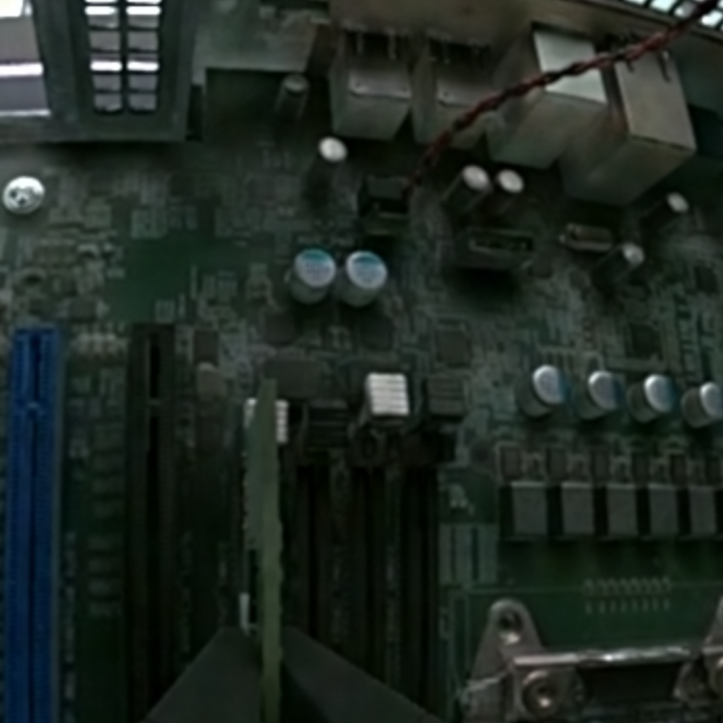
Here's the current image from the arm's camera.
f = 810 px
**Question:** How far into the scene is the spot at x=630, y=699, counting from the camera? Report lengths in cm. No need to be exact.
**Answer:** 15 centimeters

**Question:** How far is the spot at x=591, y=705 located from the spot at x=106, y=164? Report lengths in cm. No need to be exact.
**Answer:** 14 centimeters

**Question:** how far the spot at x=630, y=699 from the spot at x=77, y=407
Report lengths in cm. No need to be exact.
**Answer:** 12 centimeters

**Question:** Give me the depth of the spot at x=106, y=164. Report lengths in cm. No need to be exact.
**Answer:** 15 centimeters

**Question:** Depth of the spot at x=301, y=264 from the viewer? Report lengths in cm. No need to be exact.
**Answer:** 15 centimeters

